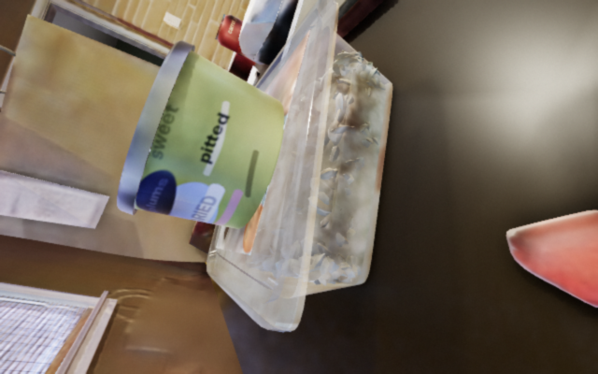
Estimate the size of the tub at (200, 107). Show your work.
Real size ≈ 7.8 cm
Opposite edges: (182, 217), (230, 72)
Size in the image = √((230 − 182)² + (217 − 72)²) = 153 px
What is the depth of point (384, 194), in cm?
16.9
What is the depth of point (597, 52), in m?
0.097
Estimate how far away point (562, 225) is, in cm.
8.5
